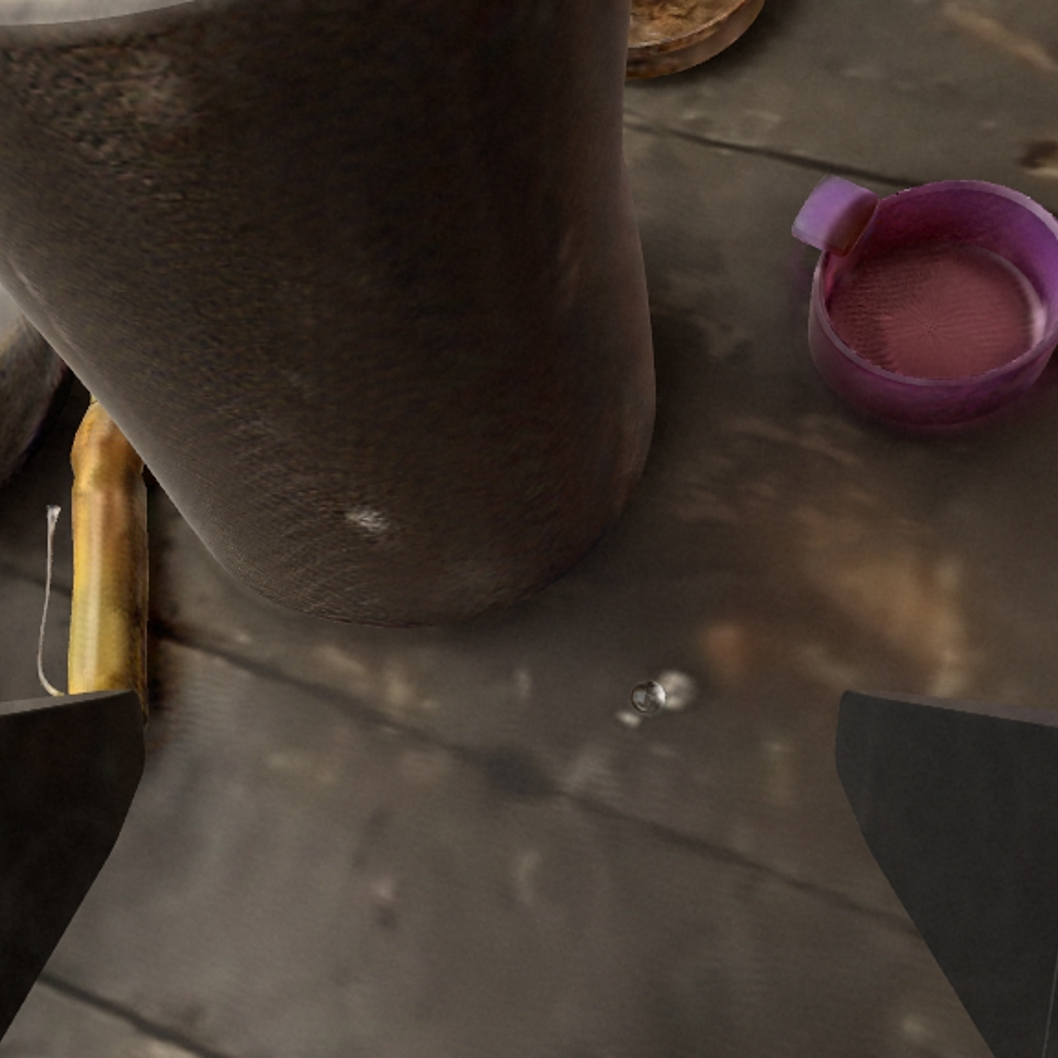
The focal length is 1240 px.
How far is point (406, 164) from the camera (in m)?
0.146
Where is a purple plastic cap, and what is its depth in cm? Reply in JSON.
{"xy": [959, 311], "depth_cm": 27.2}
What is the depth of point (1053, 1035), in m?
0.106
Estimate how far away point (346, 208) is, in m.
0.149
